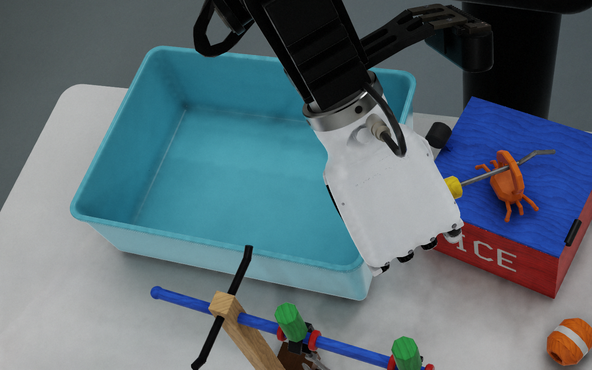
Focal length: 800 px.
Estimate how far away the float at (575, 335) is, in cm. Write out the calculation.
Physical size ≈ 4.4 cm
Opposite edges: (553, 359), (587, 323)
Size in pixels = √((587 - 553)² + (359 - 323)²) = 50 px
Depth = focal length × physical size / size in pixels = 800 × 4.4 / 50 = 70.4 cm
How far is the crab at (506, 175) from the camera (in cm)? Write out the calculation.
Physical size ≈ 5.9 cm
Opposite edges: (497, 151), (521, 215)
Size in pixels = √((521 - 497)² + (215 - 151)²) = 68 px
Depth = focal length × physical size / size in pixels = 800 × 5.9 / 68 = 69.4 cm
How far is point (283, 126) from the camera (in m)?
0.93
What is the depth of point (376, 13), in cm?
199.0
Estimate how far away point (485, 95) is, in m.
1.09
